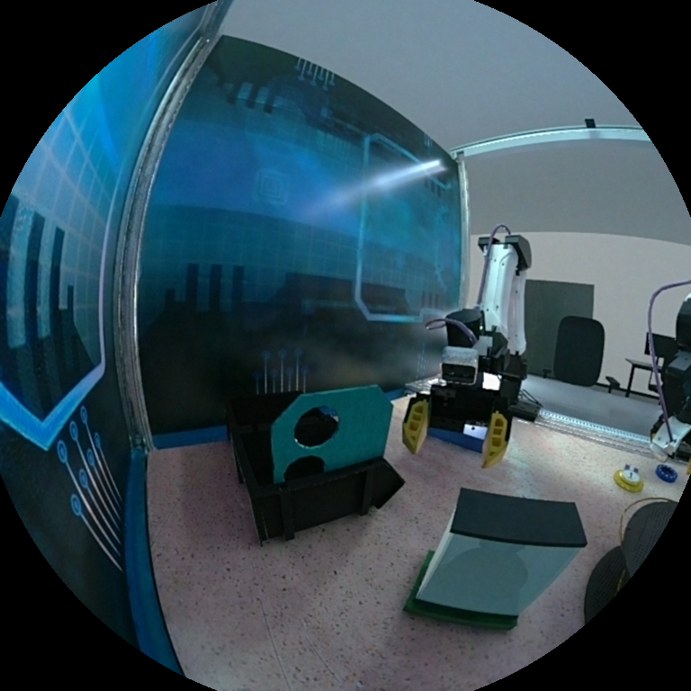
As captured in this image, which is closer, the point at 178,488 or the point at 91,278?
the point at 91,278

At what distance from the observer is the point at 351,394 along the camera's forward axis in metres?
0.211

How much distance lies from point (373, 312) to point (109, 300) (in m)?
0.581

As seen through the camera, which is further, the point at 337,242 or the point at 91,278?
the point at 337,242

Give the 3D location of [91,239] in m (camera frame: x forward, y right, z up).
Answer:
(0.161, -0.282, 0.117)

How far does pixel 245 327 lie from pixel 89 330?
0.289 metres

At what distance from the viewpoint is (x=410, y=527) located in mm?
226

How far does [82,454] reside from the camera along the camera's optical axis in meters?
0.125

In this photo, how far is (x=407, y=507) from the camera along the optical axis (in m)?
0.262

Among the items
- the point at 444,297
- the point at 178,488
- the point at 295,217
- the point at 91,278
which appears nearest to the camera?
the point at 91,278

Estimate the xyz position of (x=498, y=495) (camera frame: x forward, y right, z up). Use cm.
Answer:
(13.0, 10.4, -10.2)

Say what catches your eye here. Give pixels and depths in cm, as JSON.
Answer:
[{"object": "cover", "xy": [482, 529], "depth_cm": 10.3}, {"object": "plinth", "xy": [426, 609], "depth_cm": 11.4}, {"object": "teal octagonal panel", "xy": [371, 436], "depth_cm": 23.6}]

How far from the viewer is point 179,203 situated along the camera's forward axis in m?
0.329

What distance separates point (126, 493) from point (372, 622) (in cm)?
32.3

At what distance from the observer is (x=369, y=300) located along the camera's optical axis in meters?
0.638

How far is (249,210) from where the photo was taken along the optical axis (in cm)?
41.2

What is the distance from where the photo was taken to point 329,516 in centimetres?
23.2

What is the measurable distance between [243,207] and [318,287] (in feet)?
0.763
